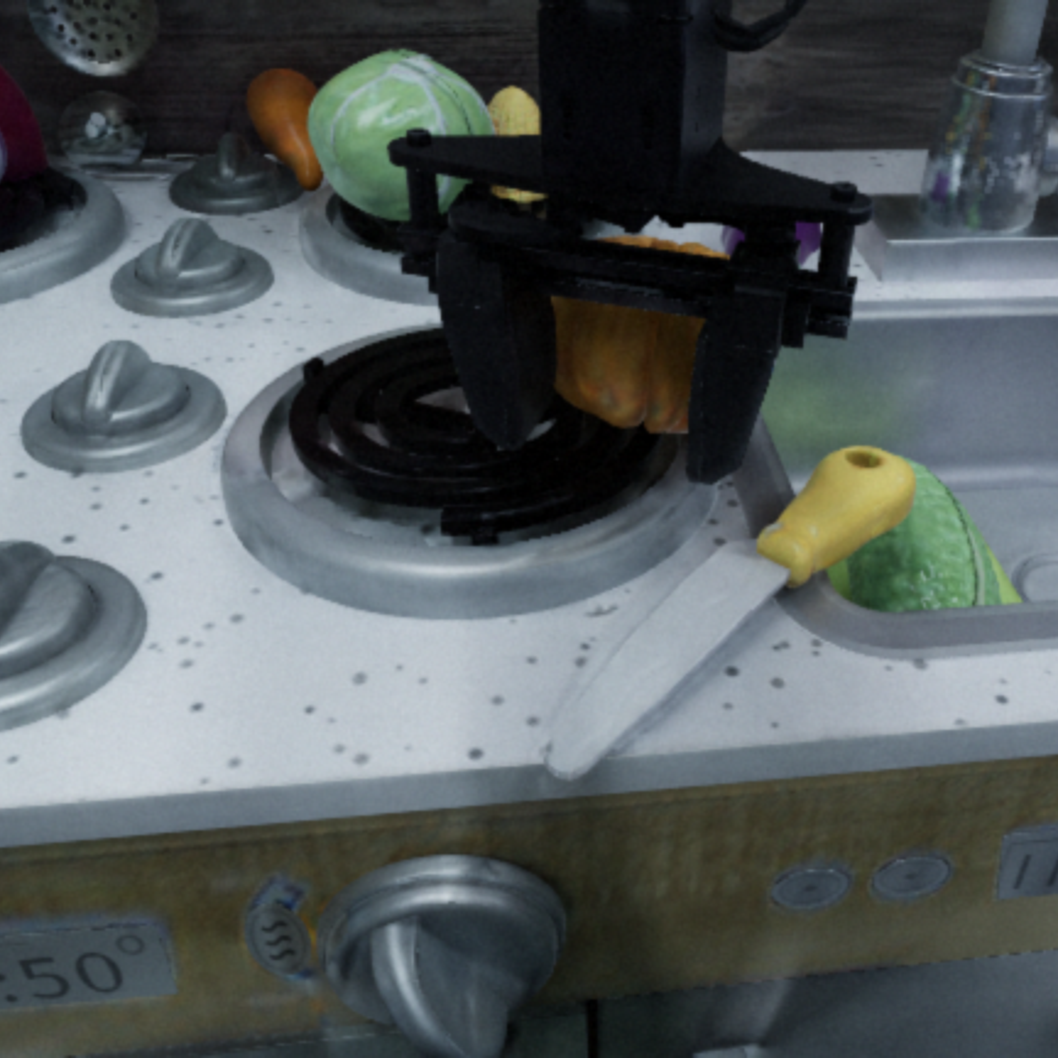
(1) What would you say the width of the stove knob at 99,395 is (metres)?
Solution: The stove knob at 99,395 is roughly 0.022 metres across.
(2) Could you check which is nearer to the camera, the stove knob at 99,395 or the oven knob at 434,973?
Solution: From the camera's viewpoint, the closer of the stove knob at 99,395 and the oven knob at 434,973 is the oven knob.
